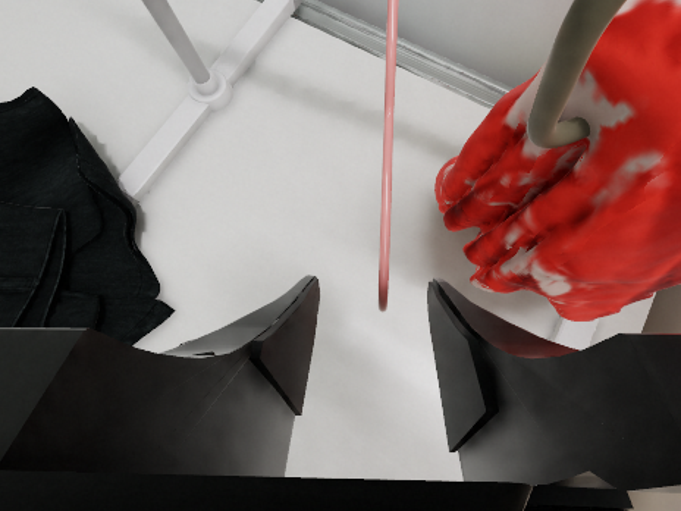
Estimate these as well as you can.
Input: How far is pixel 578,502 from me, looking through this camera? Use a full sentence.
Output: Looking through the camera, pixel 578,502 is about 6 cm away.
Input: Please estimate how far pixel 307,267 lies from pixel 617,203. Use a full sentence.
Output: The segment joining pixel 307,267 and pixel 617,203 has a length of 33 cm.
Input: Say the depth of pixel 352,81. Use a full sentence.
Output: The estimated depth of pixel 352,81 from the camera is 46 cm.
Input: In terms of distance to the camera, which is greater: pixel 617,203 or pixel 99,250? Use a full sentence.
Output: Out of pixel 617,203 and pixel 99,250, the one further from the camera is pixel 99,250.
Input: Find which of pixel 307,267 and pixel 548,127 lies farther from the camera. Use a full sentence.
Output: Of pixel 307,267 and pixel 548,127, the camera is farther from pixel 307,267.
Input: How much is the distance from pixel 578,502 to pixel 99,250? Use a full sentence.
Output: A string stretched from pixel 578,502 to pixel 99,250 would measure 49 cm.
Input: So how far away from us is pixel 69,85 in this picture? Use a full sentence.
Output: The camera sees pixel 69,85 at a depth of 51 cm.
